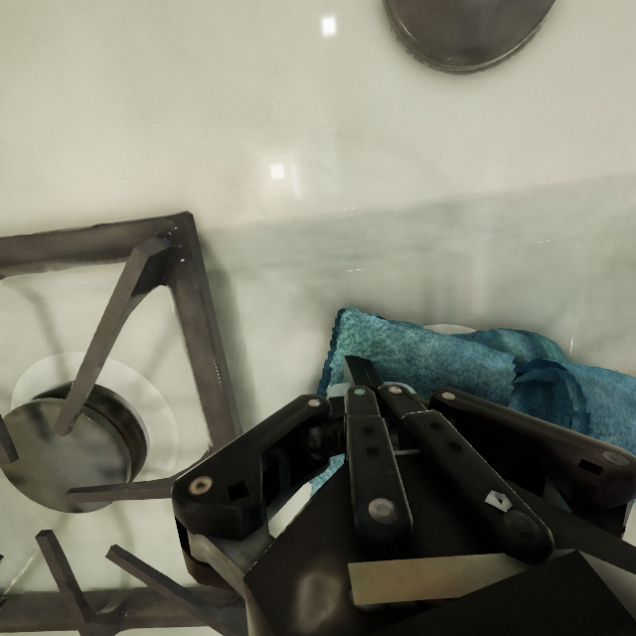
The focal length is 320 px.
[request] Which is nearer the gripper, the spot at pixel (49, 36) or the spot at pixel (367, 228)?
(A) the spot at pixel (49, 36)
(B) the spot at pixel (367, 228)
[reply] B
[request] what correction lines the end effector up with the spot at pixel (58, 140)? horizontal and vertical
(A) 13.5 centimeters to the left, then 11.1 centimeters up
(B) 13.5 centimeters to the right, then 11.1 centimeters up
(C) 13.5 centimeters to the right, then 11.1 centimeters down
(D) 13.5 centimeters to the left, then 11.1 centimeters down
[reply] A
[request] How far ahead along the tool axis is the spot at pixel (58, 140) from the TCP?
(A) 1.2 centimeters
(B) 2.4 centimeters
(C) 4.7 centimeters
(D) 9.2 centimeters
[reply] A
